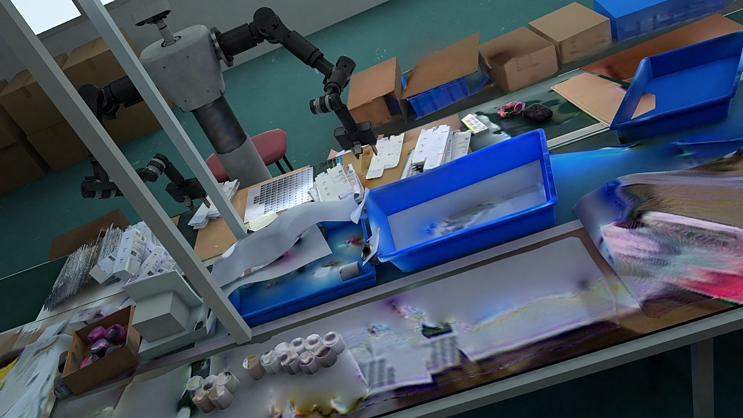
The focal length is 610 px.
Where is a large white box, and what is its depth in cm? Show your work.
Location: (170, 323)
Opposite edges: (155, 274), (181, 347)
Apparent size = sqrt((181 - 155)^2 + (347 - 274)^2) = 77 px
Physical size: about 25.9 cm
Distance = focal length * physical size / apparent size = 610 * 25.9 / 77 = 205.2 cm
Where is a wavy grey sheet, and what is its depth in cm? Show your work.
Location: (271, 242)
Opposite edges: (212, 270), (359, 194)
Apparent size = sqrt((359 - 212)^2 + (270 - 194)^2) = 165 px
Physical size: about 58.7 cm
Distance = focal length * physical size / apparent size = 610 * 58.7 / 165 = 217.0 cm
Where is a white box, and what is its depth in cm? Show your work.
Location: (130, 267)
Opposite edges: (122, 279), (137, 229)
Apparent size = sqrt((137 - 122)^2 + (279 - 229)^2) = 52 px
Physical size: about 19.9 cm
Distance = focal length * physical size / apparent size = 610 * 19.9 / 52 = 233.4 cm
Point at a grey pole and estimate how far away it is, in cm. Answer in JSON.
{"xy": [126, 52], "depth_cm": 180.7}
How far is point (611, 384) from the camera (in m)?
2.18
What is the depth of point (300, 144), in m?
4.35
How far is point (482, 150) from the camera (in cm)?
211.0
